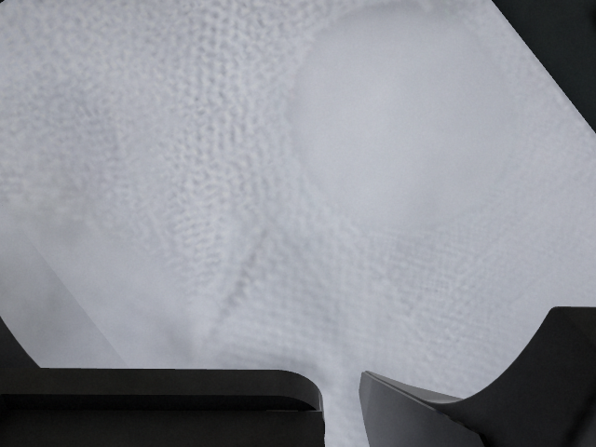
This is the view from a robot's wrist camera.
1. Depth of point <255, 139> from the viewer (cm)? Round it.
17 cm.
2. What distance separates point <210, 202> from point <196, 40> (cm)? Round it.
7 cm.
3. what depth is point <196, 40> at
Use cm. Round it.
17 cm.
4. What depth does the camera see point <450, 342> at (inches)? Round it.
7 in.
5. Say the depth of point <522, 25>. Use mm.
180 mm.
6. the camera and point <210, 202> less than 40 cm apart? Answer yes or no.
Yes.
